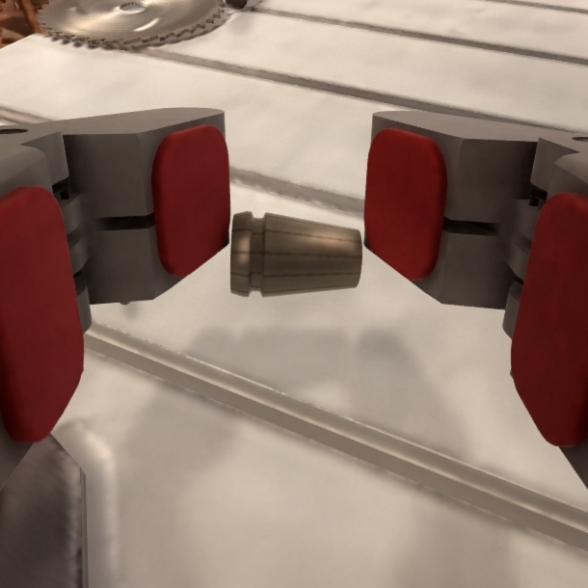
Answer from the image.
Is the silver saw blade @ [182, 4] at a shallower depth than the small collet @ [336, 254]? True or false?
False.

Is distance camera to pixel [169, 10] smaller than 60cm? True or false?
True.

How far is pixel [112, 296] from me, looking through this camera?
Somewhere near 10.8cm.

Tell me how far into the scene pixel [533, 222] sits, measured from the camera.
Estimated at 9.1cm.

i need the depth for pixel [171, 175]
Roughly 10.3cm.

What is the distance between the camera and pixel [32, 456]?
About 12.0cm.

